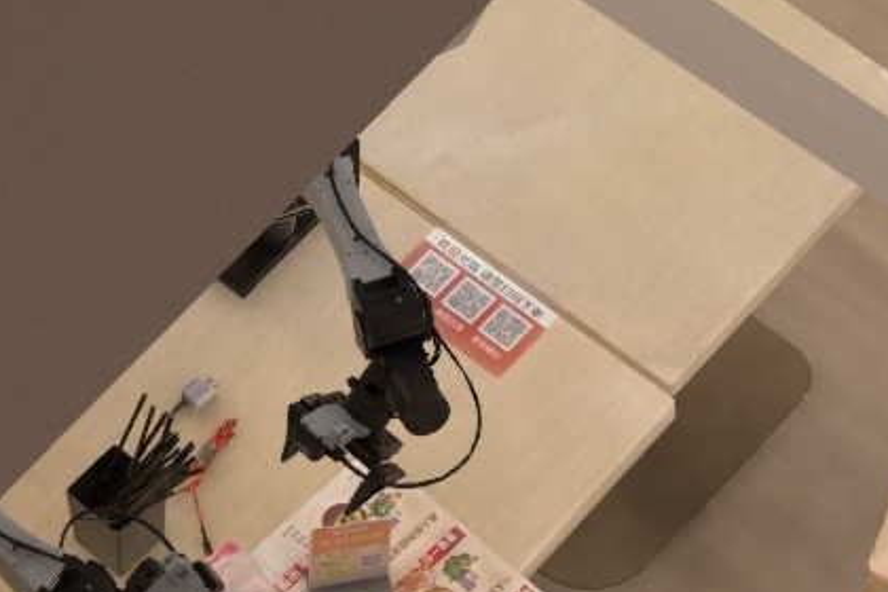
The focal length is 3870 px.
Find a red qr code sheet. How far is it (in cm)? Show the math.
Location: (449, 273)
Endpoints: (405, 256), (528, 347)
Size in pixels = sqrt((528 - 405)^2 + (347 - 256)^2) = 153 px
Actual size: about 20.1 cm
Distance from the camera = focal length * actual size / size in pixels = 3870 * 20.1 / 153 = 508.4 cm
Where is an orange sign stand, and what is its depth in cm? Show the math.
Location: (360, 559)
Endpoints: (304, 571), (388, 557)
Size in pixels = sqrt((388 - 304)^2 + (571 - 557)^2) = 85 px
Actual size: about 10.3 cm
Distance from the camera = focal length * actual size / size in pixels = 3870 * 10.3 / 85 = 469.0 cm
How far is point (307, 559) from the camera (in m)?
4.713
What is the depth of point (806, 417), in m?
5.681
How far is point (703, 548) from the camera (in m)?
5.570
